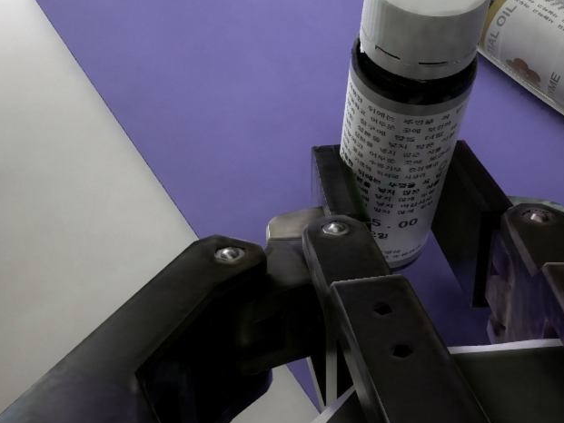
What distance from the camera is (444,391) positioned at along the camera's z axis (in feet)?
0.283

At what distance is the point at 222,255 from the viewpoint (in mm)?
122

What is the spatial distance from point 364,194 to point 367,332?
0.217ft

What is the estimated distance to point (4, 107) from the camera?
23.0 centimetres

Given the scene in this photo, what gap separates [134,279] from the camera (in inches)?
7.59

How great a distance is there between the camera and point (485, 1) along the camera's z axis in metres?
0.123

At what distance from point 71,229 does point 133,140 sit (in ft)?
0.111

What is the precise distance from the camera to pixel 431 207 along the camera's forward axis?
6.52 inches

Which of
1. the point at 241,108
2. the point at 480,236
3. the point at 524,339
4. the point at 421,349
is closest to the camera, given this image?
the point at 421,349

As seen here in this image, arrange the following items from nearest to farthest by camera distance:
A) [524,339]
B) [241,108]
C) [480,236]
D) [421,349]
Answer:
1. [421,349]
2. [524,339]
3. [480,236]
4. [241,108]

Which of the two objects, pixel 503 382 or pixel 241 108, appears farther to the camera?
pixel 241 108

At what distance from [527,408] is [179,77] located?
17.1cm

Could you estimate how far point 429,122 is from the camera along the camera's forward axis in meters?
0.139

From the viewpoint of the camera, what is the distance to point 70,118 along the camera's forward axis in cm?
22.8

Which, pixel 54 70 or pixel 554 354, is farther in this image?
pixel 54 70

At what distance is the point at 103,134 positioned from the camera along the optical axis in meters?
0.224

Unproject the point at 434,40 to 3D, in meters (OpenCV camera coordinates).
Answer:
(0.025, -0.028, 0.124)

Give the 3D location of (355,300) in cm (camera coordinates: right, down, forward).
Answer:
(1.0, 1.2, 10.3)

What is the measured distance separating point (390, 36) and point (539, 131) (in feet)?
0.374

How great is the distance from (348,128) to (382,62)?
23 millimetres

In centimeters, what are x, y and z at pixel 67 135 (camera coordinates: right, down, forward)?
(-6.4, -2.2, 22.3)

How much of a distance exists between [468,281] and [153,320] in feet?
0.228

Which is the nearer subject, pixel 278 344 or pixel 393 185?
pixel 278 344
